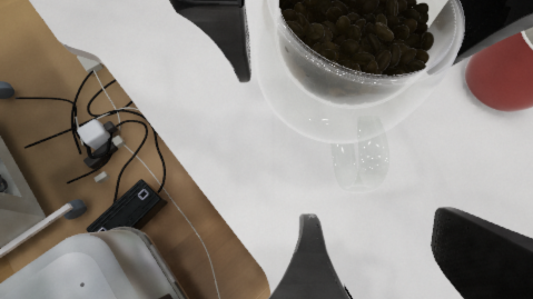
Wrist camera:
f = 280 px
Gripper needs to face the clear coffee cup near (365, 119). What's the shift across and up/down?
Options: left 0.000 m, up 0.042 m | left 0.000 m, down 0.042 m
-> left 0.000 m, up 0.042 m
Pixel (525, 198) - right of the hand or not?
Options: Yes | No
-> Yes
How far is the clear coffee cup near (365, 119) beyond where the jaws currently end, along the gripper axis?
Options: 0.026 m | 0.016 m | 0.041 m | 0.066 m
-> 0.016 m
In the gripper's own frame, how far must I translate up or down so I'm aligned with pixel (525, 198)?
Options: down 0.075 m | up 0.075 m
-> down 0.075 m
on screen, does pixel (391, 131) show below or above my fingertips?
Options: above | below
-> above
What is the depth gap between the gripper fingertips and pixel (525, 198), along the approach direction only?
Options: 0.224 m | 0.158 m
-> 0.158 m
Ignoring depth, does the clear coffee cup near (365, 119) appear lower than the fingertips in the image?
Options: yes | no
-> no
